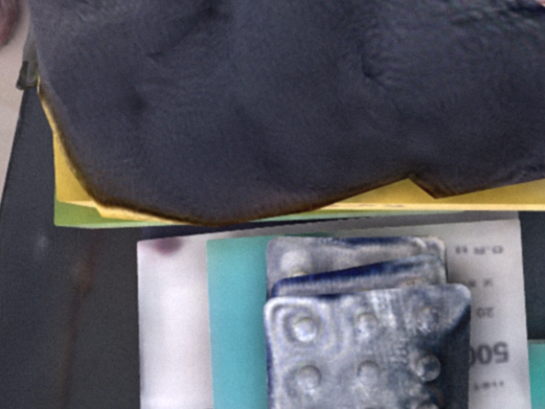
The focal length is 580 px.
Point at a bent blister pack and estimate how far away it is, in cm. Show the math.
Location: (343, 377)
Endpoints: (266, 379), (469, 364)
Apparent span = √((469 - 266)² + (379 - 364)²) = 204 px
True span ≈ 6.5 cm
Depth = focal length × true span / apparent span = 580 × 6.5 / 204 = 18.5 cm
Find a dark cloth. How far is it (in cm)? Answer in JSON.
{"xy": [195, 3], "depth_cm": 14.9}
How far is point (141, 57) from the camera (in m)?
0.152
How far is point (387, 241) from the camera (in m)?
0.199
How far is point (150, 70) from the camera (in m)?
0.155
